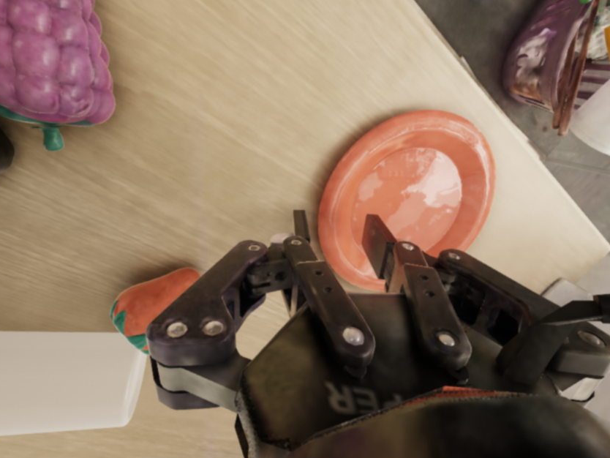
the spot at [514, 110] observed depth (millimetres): 389
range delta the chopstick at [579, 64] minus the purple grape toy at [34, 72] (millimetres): 199
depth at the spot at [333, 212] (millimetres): 181
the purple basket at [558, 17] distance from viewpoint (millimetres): 342
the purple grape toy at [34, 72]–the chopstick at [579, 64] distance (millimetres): 440
